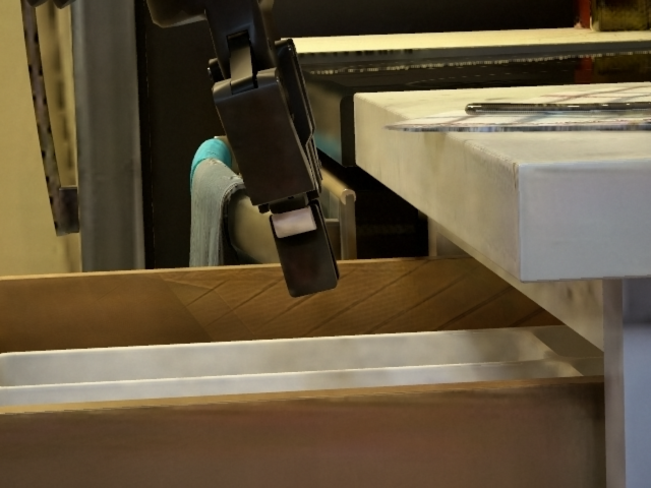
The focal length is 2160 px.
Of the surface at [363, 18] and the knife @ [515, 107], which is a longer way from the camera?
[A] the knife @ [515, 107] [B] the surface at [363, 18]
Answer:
B
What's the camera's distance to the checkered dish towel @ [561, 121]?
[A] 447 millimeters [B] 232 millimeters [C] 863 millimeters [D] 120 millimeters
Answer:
C
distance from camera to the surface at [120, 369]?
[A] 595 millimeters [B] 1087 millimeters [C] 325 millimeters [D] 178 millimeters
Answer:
B
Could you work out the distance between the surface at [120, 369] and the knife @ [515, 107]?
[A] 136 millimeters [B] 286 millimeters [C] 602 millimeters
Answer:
B
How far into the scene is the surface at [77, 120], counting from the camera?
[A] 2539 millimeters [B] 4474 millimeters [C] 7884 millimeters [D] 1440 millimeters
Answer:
A
